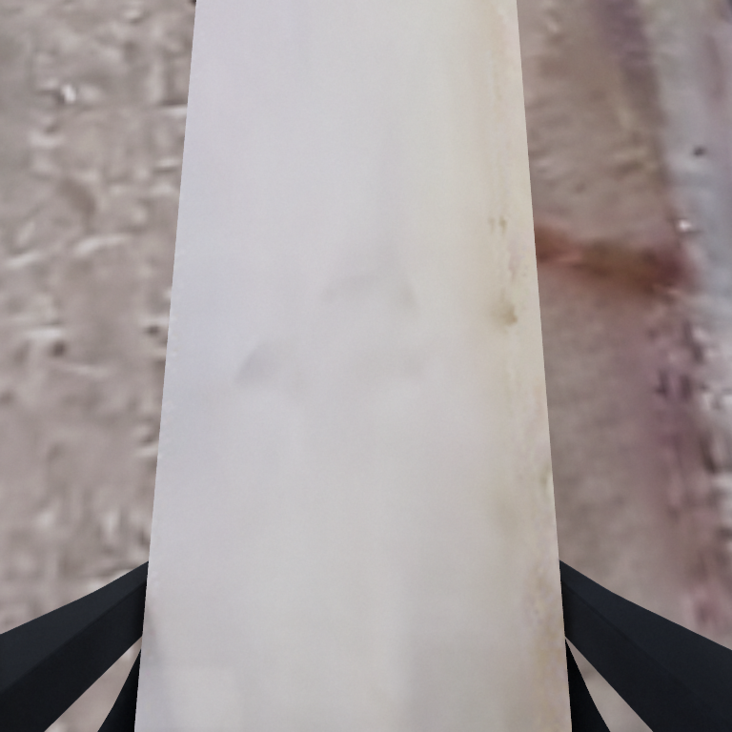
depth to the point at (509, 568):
4 inches
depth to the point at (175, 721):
3 inches
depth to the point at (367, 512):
4 inches
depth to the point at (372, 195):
4 inches
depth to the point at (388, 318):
4 inches
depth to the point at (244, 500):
4 inches
